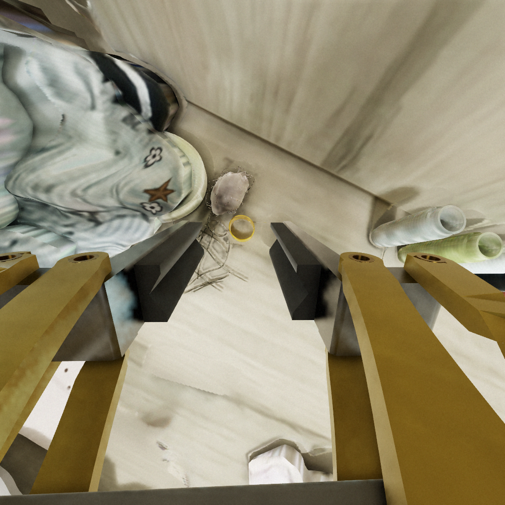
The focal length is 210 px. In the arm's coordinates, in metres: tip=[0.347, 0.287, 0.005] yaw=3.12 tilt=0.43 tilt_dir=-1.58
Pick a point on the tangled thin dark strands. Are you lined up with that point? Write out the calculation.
Tangled thin dark strands: at (212, 282)
Where the gripper would land: (238, 243)
Error right in the image ≈ -0.017 m
Error up in the image ≈ -0.028 m
Image right, in the arm's axes = (cos(yaw), sin(yaw)) = (cos(3.12), sin(3.12)) = (-1.000, 0.022)
Image up, in the arm's axes = (-sin(yaw), cos(yaw)) = (-0.022, -1.000)
Move = error right × image right + error up × image up = -0.017 × (-1.000, 0.022) + (-0.028) × (-0.022, -1.000) = (0.018, 0.028) m
Goal = tip + move = (0.347, 0.287) + (0.018, 0.028) = (0.365, 0.315) m
Distance to move = √(0.018² + 0.028²) = 0.033 m
Lined up (within 0.02 m)? 0.033 ≥ 0.02, so no
